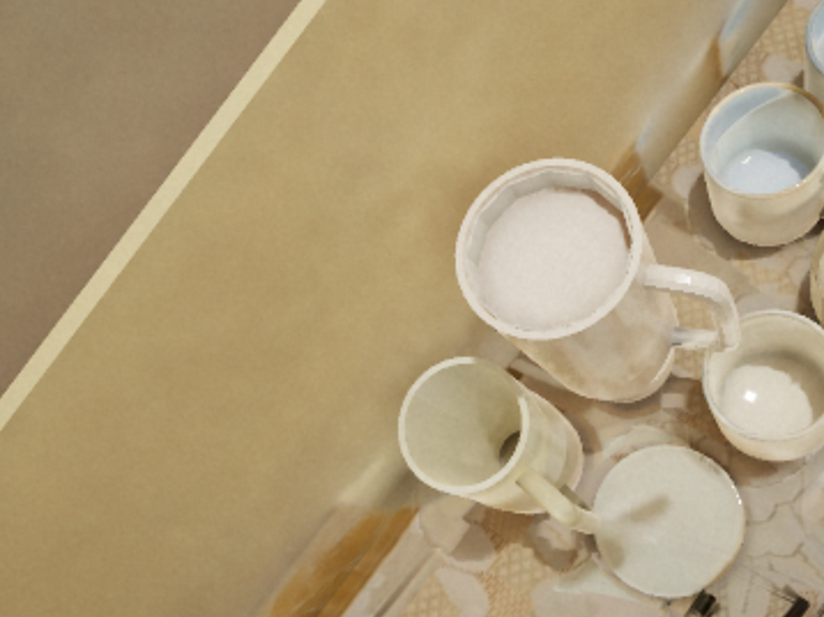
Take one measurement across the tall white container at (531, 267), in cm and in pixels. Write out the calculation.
Real size ≈ 9.0 cm
Opposite edges: (489, 310), (609, 190)
Apparent size = √((609 − 489)² + (310 − 190)²) = 170 px
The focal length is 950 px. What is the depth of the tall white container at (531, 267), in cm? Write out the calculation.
Depth = focal length × real size / apparent size = 950 × 9.0 / 170 = 50.3 cm
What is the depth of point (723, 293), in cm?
49.0
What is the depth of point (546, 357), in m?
0.522
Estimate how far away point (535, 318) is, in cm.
50.4
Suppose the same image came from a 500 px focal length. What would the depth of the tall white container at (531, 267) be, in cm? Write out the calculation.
Depth = focal length × real size / apparent size = 500 × 9.0 / 170 = 26.5 cm
